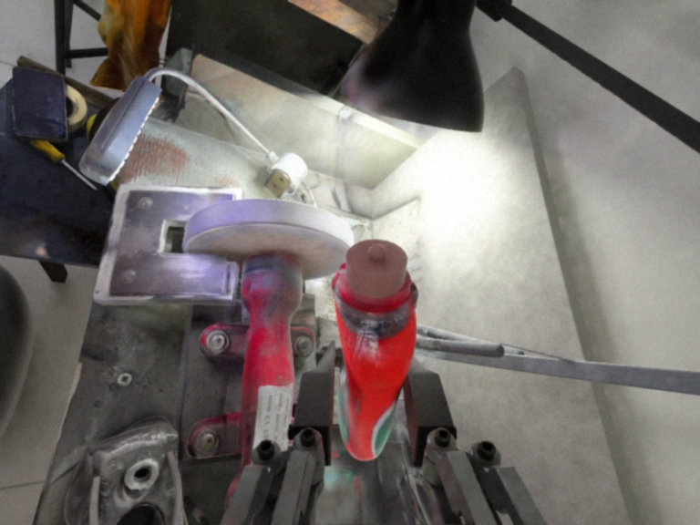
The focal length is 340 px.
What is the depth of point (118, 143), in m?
0.195
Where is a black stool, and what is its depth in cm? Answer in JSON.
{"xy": [63, 45], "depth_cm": 87.4}
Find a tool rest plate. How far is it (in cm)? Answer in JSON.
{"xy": [138, 263], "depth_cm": 26.8}
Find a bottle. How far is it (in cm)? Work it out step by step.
Location: (377, 293)
Edge pixels: (342, 351), (414, 347)
Size in the image = √((414 - 342)² + (351 - 347)²) = 72 px
Real size ≈ 2.7 cm
Distance = focal length · real size / size in the image = 340 · 2.7 / 72 = 12.8 cm
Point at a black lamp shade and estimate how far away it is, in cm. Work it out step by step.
Location: (420, 66)
Edge pixels: (350, 66), (478, 66)
Size in the image = 478 - 350 = 128 px
Real size ≈ 9.6 cm
Distance = focal length · real size / size in the image = 340 · 9.6 / 128 = 25.5 cm
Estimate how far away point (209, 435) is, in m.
0.249
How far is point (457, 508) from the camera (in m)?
0.093
